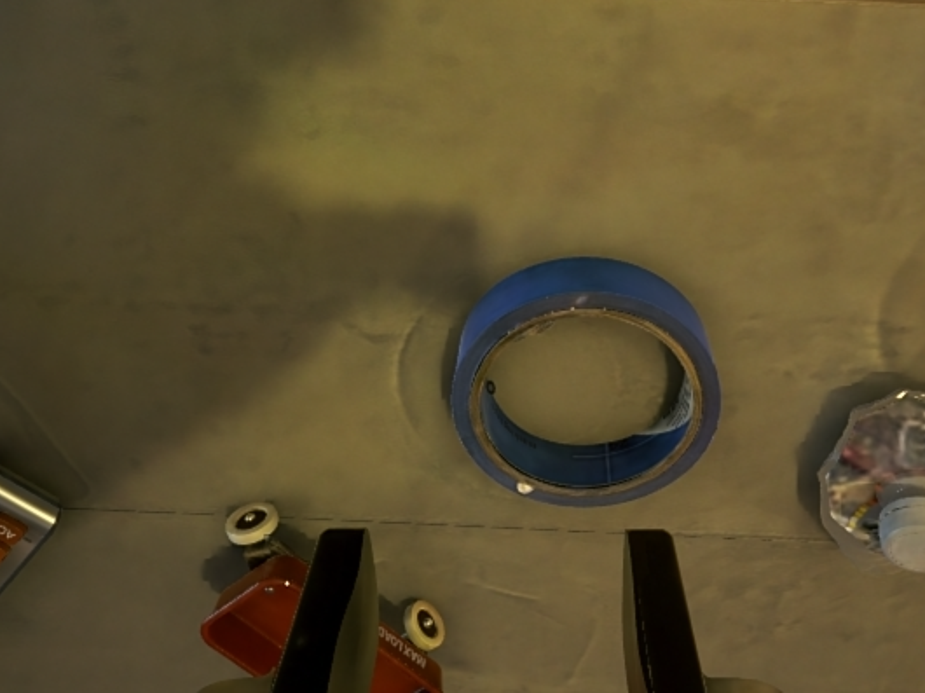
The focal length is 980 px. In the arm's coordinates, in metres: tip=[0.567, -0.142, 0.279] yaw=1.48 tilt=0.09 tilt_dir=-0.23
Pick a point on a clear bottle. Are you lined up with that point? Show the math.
Clear bottle: pixel (873, 465)
Spot straight below the gripper: (524, 123)
Offset right in the picture ≈ 0.124 m
Offset up in the picture ≈ -0.117 m
Picture right, in the arm's axes = (cos(yaw), sin(yaw)) = (cos(1.48), sin(1.48)) = (0.091, 0.996)
Picture up, in the arm's axes = (-sin(yaw), cos(yaw)) = (-0.996, 0.091)
Move = offset right × picture right + offset up × picture up = 0.124 × (0.091, 0.996) + (-0.117) × (-0.996, 0.091) = (0.128, 0.113) m
New position = tip + move = (0.567, -0.142) + (0.128, 0.113) = (0.695, -0.029) m
Length of the move = √(0.128² + 0.113²) = 0.171 m
Lined up (within 0.02 m)? 0.171 ≥ 0.02, so no
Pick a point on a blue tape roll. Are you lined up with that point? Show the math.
Blue tape roll: pixel (596, 276)
Spot straight below the gripper: (524, 123)
Offset right in the picture ≈ 0.025 m
Offset up in the picture ≈ -0.049 m
Picture right, in the arm's axes = (cos(yaw), sin(yaw)) = (cos(1.48), sin(1.48)) = (0.091, 0.996)
Picture up, in the arm's axes = (-sin(yaw), cos(yaw)) = (-0.996, 0.091)
Move = offset right × picture right + offset up × picture up = 0.025 × (0.091, 0.996) + (-0.049) × (-0.996, 0.091) = (0.051, 0.020) m
New position = tip + move = (0.567, -0.142) + (0.051, 0.020) = (0.618, -0.122) m
Length of the move = √(0.051² + 0.020²) = 0.055 m
Lined up (within 0.02 m)? 0.055 ≥ 0.02, so no
